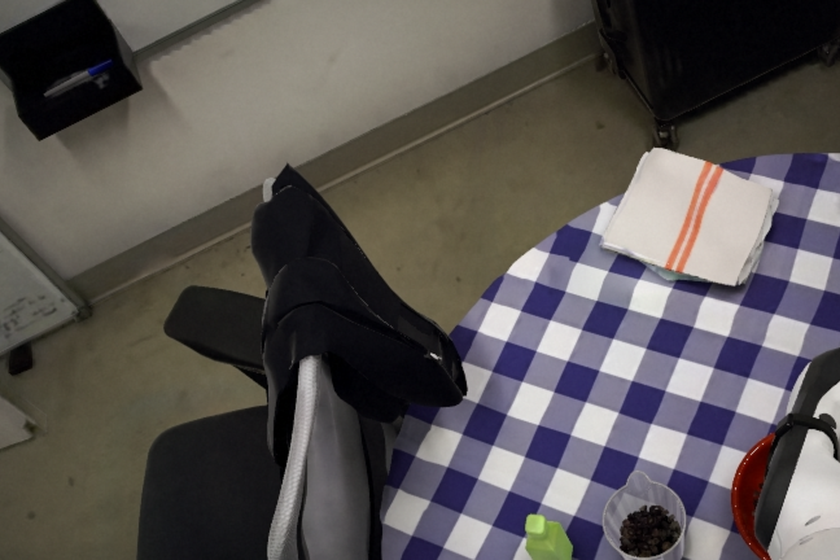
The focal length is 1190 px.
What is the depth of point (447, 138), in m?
2.601
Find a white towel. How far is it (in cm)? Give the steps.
Location: (718, 227)
Opposite edges: (624, 193), (762, 252)
Size in pixels = √((762 - 624)² + (252 - 193)²) = 150 px
Actual size ≈ 18.2 cm
Depth = focal length × actual size / size in pixels = 1190 × 18.2 / 150 = 144.4 cm
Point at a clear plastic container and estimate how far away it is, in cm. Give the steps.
Location: (628, 497)
Opposite edges: (602, 515), (685, 515)
Size in pixels = 685 - 602 = 83 px
Actual size ≈ 8.2 cm
Depth = focal length × actual size / size in pixels = 1190 × 8.2 / 83 = 117.6 cm
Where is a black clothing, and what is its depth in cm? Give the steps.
Location: (296, 245)
Opposite edges: (270, 199), (370, 418)
Size in pixels = √((370 - 270)² + (418 - 199)²) = 241 px
Actual size ≈ 25.2 cm
Depth = focal length × actual size / size in pixels = 1190 × 25.2 / 241 = 124.4 cm
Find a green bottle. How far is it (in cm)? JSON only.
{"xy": [550, 536], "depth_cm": 121.0}
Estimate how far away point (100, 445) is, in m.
2.463
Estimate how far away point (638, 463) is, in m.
1.319
